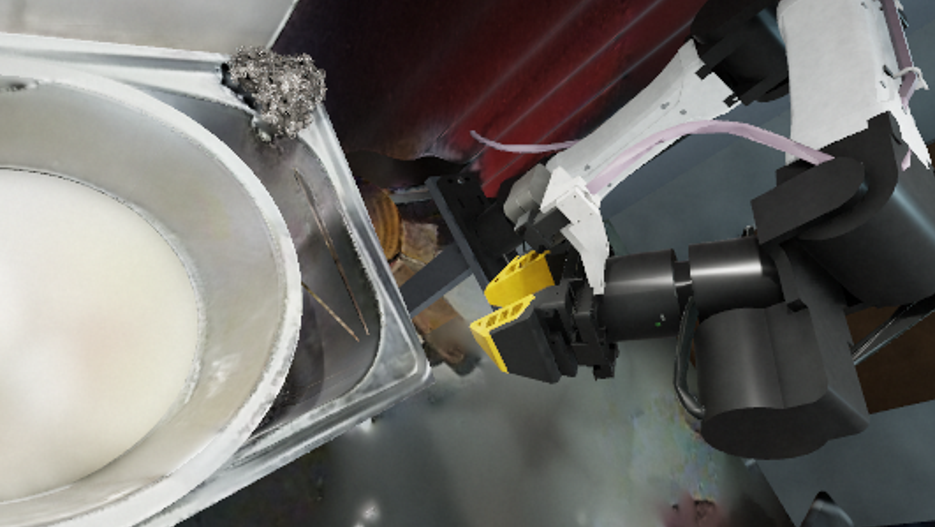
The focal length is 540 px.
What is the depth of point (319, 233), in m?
0.598
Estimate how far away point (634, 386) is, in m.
2.083
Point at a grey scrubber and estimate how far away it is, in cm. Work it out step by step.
Position in the image: (270, 80)
Edges: (248, 49), (309, 110)
Size in the image = √((309 - 248)² + (110 - 49)²) = 86 px
Physical size ≈ 8.3 cm
Depth = focal length × physical size / size in the image = 540 × 8.3 / 86 = 52.1 cm
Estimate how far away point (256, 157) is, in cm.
60.4
